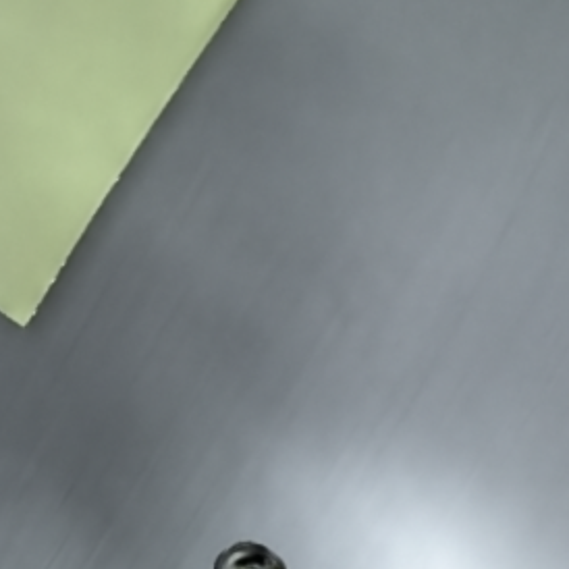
Prompt: Please report the distance between the lens and the point at (158, 391). Tell me briefly.
Response: Estimated at 20.5 cm.

Prompt: Please report the distance between the lens and the point at (202, 225). Tell me briefly.
Response: Estimated at 20.5 cm.

Prompt: Please report the distance between the lens and the point at (142, 75). Tell me briefly.
Response: Estimated at 20.0 cm.

Prompt: Please report the distance between the lens and the point at (127, 231). Tell me briefly.
Response: Estimated at 20.3 cm.

Prompt: Please report the distance between the lens and the point at (312, 555). Tell me briefly.
Response: Estimated at 21.0 cm.

Prompt: Please report the distance between the lens and the point at (61, 314). Tell me briefly.
Response: Estimated at 20.1 cm.

